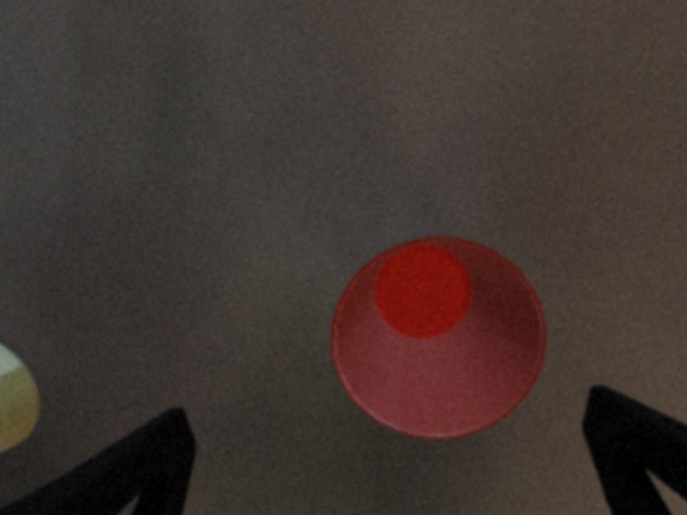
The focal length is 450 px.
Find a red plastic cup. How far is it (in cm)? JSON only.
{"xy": [446, 351], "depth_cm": 22.3}
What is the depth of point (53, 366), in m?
0.26
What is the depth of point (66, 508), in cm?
6.9
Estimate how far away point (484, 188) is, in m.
0.22
